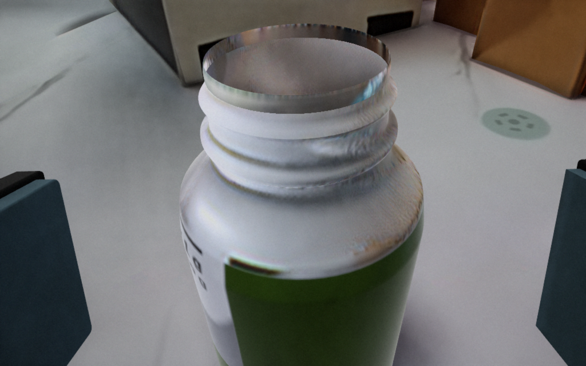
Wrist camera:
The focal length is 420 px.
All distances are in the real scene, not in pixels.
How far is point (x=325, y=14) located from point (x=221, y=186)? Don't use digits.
Twenty-seven centimetres
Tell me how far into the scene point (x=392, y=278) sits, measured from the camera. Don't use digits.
Seven centimetres
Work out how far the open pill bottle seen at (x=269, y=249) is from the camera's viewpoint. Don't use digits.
Seven centimetres
